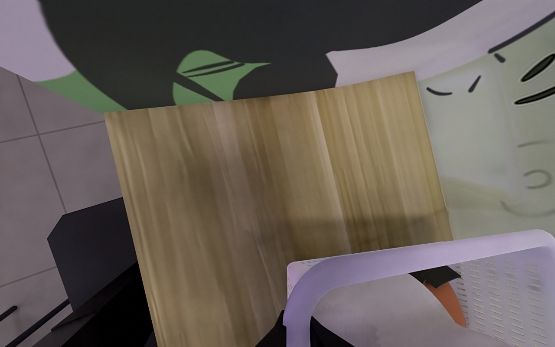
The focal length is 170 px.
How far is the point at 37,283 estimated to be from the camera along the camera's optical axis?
76.4cm

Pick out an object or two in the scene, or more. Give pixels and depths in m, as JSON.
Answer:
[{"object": "white plastic basket", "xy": [298, 309], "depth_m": 0.104}, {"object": "stool", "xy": [63, 305], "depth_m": 0.687}]

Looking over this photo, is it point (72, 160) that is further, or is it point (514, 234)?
point (72, 160)

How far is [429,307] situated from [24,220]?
1.399 m

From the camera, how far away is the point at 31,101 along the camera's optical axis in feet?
2.601

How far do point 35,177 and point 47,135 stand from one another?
0.656 feet

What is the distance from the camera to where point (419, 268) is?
13.5 cm

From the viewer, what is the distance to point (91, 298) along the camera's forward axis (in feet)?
1.293

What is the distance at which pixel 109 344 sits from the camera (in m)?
0.366

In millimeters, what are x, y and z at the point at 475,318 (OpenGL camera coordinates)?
(288, -211, -252)

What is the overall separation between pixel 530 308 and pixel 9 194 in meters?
1.588

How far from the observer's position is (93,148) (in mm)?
837

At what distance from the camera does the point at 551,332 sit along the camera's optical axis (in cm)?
20.2

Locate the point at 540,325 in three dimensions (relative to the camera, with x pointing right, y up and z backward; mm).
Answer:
(317, -183, -208)

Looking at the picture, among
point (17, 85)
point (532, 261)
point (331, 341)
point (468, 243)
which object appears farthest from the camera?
point (17, 85)

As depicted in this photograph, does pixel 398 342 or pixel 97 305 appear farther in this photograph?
pixel 97 305

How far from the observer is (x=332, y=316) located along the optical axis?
0.160 m

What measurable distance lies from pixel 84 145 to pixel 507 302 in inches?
55.26
